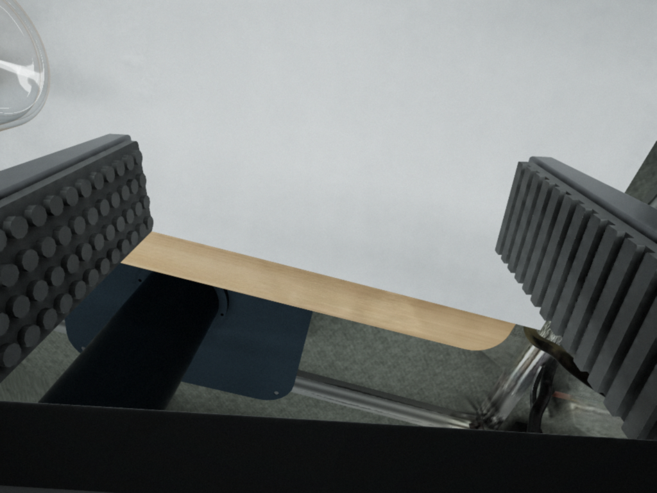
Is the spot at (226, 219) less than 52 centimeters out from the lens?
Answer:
Yes.
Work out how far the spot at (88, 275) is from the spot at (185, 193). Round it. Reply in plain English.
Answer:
Best guess: 19 centimeters.
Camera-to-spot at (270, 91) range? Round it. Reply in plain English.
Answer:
That's 21 centimeters.
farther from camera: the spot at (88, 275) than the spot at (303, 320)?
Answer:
No.
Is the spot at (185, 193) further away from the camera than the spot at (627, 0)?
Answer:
Yes.
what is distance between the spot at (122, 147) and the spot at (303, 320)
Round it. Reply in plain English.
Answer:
About 77 centimeters.
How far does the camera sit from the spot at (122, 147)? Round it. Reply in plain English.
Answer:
That's 8 centimeters.
